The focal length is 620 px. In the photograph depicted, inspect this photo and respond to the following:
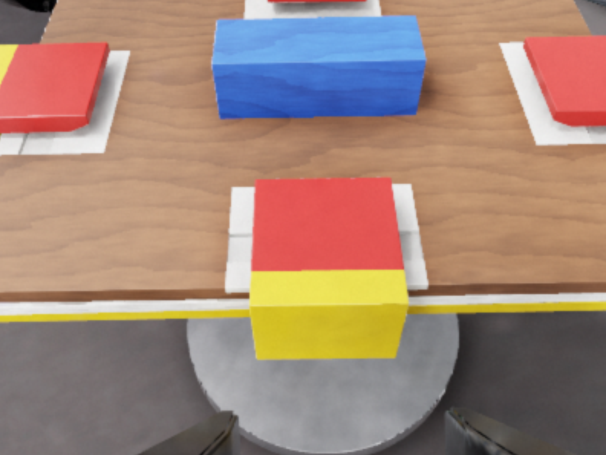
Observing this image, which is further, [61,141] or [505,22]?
[505,22]

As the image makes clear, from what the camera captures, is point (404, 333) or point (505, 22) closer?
point (505, 22)

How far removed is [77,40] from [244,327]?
111mm

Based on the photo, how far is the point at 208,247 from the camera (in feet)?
0.381

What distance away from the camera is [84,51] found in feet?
0.470

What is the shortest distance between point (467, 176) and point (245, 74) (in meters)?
0.050

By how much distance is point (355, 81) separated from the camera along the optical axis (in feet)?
0.428

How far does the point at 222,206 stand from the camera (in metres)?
0.122

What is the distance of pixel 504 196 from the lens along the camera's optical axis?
0.123m

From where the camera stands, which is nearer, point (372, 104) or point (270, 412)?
point (372, 104)

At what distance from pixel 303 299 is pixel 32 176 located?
0.215 feet

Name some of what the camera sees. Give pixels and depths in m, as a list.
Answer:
- red yellow block [338,290]: 0.103 m

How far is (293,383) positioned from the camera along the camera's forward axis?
0.207m

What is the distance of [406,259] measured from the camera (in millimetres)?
116

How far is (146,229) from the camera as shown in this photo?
0.119 m

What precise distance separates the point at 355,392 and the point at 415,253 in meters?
0.101

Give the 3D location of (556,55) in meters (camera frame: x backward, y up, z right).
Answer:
(-0.141, 0.039, 0.057)

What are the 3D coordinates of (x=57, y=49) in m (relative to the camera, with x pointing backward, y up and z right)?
(-0.144, 0.042, -0.058)
